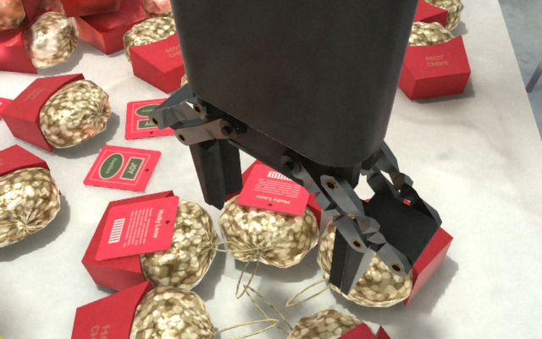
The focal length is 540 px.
Question: Pixel 102,178 vs pixel 118,299, which is nearer the lens?
Answer: pixel 118,299

Question: What distance separates pixel 373,175 from the camera? I need it in inches. Digits only.
Answer: 9.8

Question: the depth at pixel 298,126? I need it in inches. Digits only.
Answer: 8.0

Question: Estimate depth: pixel 240,169. I need it in inches. Digits only.
Answer: 12.7

Question: i need the depth for pixel 365,297
I need it in inches. Digits only.
Answer: 14.2

Question: Find the depth of pixel 201,250. I need it in inches. Digits only.
Answer: 15.0

Question: How far is pixel 365,297 from pixel 240,169? I need it in inches. Digits only.
Answer: 4.9

